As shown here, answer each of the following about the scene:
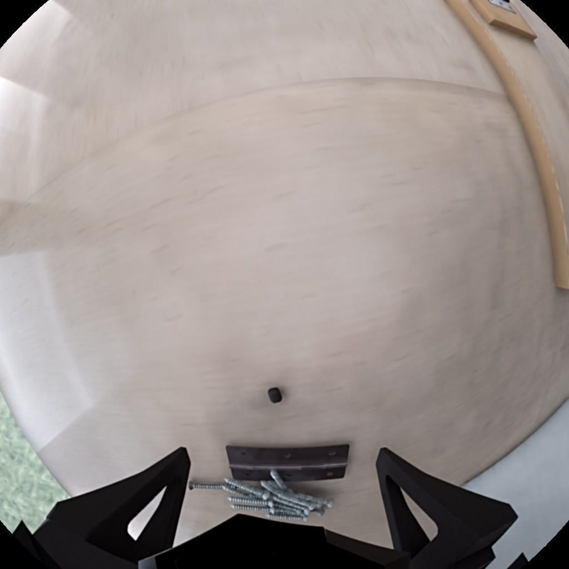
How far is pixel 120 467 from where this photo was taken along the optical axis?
136 millimetres

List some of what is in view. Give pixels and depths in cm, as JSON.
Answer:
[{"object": "large dark hinge", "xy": [260, 457], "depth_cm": 12.4}]

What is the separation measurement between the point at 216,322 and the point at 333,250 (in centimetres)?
6.2

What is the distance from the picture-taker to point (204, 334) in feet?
0.38

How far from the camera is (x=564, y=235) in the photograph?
0.09 meters

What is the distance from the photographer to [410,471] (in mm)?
75

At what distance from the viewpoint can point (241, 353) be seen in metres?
0.12

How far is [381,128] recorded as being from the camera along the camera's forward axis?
9.8 centimetres

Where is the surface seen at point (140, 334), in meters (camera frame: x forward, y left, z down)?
(0.116, 0.074, 0.026)

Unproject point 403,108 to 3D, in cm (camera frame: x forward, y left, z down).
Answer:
(9.6, -5.9, -8.7)

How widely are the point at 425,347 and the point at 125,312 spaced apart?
156 millimetres

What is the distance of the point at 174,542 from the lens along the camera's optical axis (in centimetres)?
15.8

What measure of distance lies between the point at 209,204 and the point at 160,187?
0.03m

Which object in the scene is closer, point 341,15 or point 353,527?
point 341,15

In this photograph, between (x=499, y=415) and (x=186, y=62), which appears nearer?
(x=186, y=62)

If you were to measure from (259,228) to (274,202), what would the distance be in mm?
13

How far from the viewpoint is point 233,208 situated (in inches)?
4.15

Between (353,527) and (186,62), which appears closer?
(186,62)
